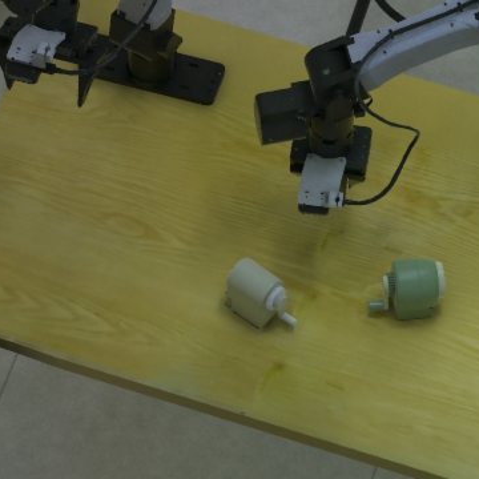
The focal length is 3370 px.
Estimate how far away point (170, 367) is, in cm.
444.6
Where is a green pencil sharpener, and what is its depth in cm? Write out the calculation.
Position in the image: (418, 294)
Endpoints: (382, 289), (445, 289)
Size in pixels = 445 - 382 = 63 px
Real size ≈ 8.4 cm
Distance = focal length × real size / size in pixels = 3370 × 8.4 / 63 = 449.3 cm
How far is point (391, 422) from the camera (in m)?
4.402
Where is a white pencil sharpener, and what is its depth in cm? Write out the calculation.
Position in the image: (244, 284)
Endpoints: (228, 275), (295, 323)
Size in pixels = √((295 - 228)² + (323 - 275)²) = 82 px
Real size ≈ 11.0 cm
Distance = focal length × real size / size in pixels = 3370 × 11.0 / 82 = 452.1 cm
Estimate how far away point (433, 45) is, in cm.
426.6
